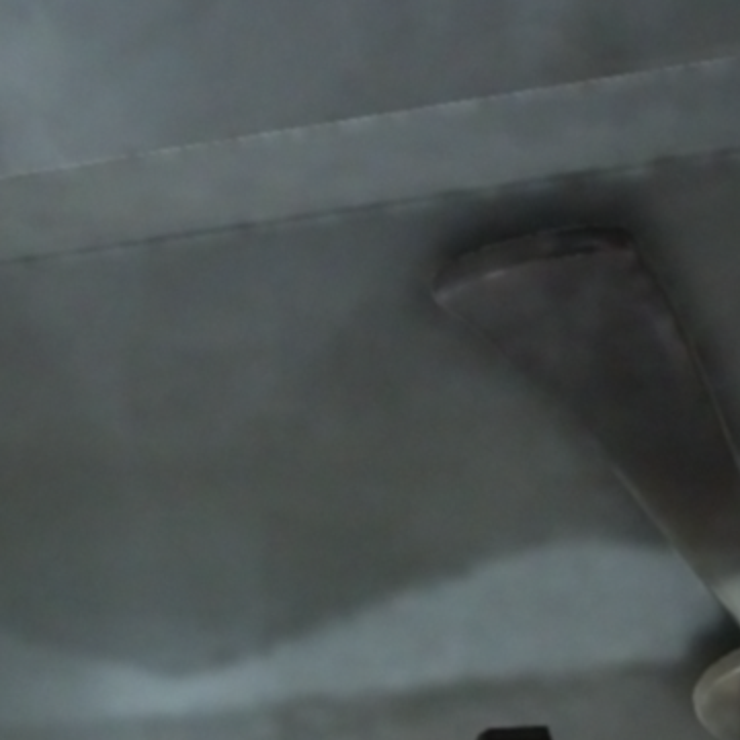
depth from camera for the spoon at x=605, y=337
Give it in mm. 168
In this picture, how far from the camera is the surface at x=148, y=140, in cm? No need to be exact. 33
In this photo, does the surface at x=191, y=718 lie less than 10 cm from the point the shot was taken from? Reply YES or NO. NO
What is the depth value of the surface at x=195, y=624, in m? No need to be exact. 0.23
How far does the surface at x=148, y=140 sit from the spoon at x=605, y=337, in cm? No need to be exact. 18
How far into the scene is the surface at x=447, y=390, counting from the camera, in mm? 181
